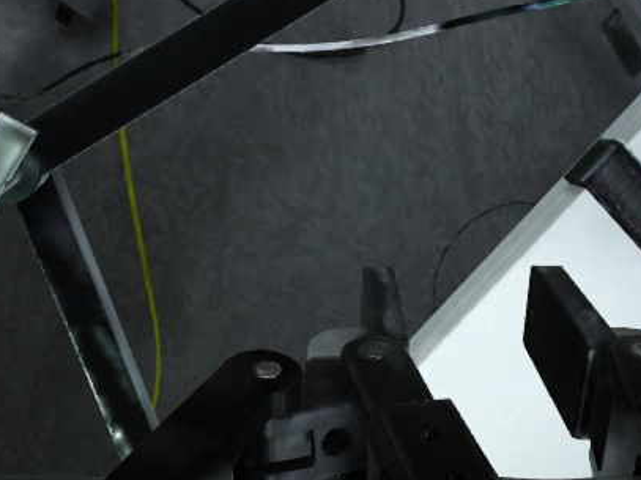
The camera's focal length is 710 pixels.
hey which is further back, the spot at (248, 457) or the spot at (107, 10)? The spot at (107, 10).
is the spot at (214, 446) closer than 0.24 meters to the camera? Yes.
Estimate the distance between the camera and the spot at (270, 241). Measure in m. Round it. 1.3 meters.
